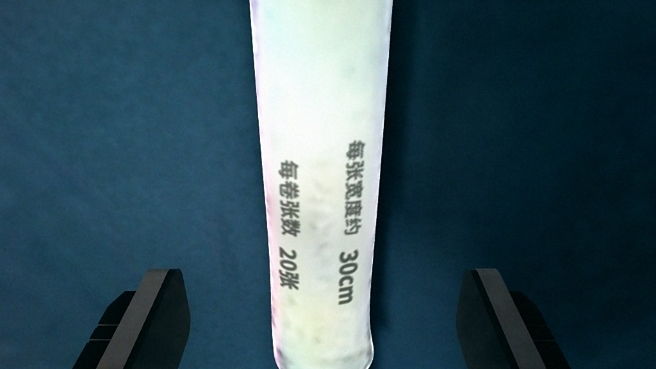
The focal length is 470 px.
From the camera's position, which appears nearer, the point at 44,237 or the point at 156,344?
the point at 156,344

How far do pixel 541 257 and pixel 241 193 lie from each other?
138mm

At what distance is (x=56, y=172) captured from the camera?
19.0 cm

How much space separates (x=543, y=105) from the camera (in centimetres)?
17.8

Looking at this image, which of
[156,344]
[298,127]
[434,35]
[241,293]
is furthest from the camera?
[241,293]

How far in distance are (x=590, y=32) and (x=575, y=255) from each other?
10.2 cm

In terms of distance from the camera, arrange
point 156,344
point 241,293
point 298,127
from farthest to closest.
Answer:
point 241,293, point 298,127, point 156,344

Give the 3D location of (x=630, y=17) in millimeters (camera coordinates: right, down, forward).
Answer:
(104, -58, 163)

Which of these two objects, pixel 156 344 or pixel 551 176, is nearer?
pixel 156 344

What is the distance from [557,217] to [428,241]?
0.183 ft

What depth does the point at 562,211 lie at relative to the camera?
0.666ft

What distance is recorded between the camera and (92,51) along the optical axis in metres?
0.166

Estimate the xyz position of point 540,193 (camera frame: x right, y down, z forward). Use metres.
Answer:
(0.089, 0.004, 0.198)

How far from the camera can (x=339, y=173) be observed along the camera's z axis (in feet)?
0.491

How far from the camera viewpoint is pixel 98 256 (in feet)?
0.696

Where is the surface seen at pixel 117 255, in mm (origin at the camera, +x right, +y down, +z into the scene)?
(-95, 32, 212)

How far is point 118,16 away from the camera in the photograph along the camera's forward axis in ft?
0.525

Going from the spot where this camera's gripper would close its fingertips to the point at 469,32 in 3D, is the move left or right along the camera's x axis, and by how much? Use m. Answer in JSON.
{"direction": "right", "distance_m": 0.051}

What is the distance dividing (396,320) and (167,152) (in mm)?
136

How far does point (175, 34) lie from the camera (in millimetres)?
163

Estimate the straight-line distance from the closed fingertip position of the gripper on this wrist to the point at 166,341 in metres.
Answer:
0.038

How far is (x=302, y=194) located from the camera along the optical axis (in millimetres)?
154

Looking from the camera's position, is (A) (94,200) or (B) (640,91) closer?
(B) (640,91)

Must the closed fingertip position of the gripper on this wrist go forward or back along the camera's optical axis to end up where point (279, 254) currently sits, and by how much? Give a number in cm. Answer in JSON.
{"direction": "forward", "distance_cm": 5.3}

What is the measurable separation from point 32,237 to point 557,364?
209 mm

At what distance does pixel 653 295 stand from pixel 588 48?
5.35 inches

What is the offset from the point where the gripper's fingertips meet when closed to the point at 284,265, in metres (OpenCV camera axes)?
(-0.015, 0.002, 0.054)
